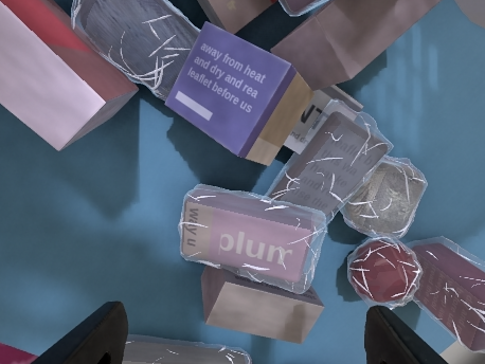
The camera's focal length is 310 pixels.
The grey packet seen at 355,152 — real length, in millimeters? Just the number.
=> 51
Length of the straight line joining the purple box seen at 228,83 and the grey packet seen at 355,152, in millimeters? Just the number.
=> 67
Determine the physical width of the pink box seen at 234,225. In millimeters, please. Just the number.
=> 41
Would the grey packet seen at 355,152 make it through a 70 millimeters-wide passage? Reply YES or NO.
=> YES.
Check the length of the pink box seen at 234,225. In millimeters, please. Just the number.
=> 67
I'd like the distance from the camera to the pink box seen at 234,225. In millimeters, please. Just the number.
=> 145
